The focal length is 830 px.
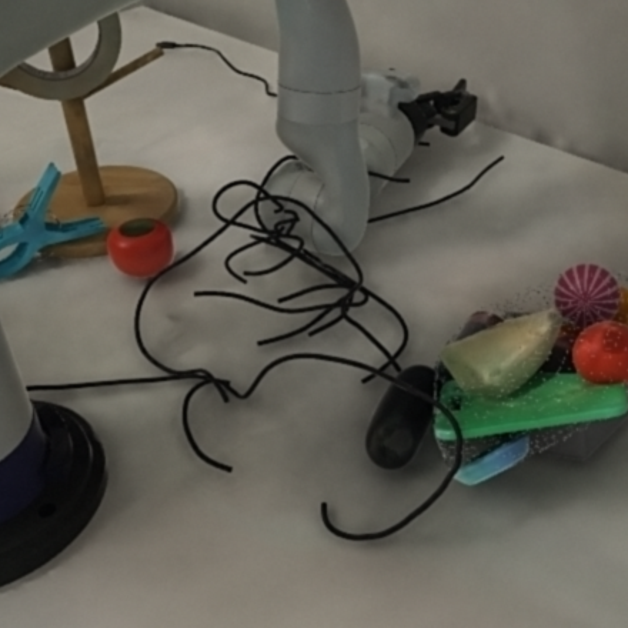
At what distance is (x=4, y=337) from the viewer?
0.497 m

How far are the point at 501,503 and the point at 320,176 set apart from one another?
0.323 m

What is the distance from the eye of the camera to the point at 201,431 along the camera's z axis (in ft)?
1.976

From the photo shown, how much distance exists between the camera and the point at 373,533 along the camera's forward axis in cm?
52.4

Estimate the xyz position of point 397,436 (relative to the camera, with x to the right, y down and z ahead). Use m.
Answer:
(0.054, 0.079, 0.542)

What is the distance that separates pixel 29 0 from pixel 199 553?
1.074 feet

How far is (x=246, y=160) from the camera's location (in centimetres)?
93.6

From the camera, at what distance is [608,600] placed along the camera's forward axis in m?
0.477

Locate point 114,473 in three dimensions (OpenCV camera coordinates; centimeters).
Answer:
(-13.6, 10.8, 57.6)

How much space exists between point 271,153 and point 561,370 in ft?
1.607

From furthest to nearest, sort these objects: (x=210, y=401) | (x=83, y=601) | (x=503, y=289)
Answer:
(x=503, y=289), (x=210, y=401), (x=83, y=601)

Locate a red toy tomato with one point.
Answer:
[126, 249]

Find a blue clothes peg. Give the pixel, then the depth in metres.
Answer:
(29, 229), 0.761 metres

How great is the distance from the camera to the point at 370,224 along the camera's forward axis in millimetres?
814

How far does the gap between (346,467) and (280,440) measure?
53 millimetres

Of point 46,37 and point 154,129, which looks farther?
point 154,129

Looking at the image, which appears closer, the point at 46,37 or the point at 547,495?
the point at 46,37

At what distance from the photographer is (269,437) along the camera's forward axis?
59.4cm

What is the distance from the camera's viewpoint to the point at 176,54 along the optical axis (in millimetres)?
1213
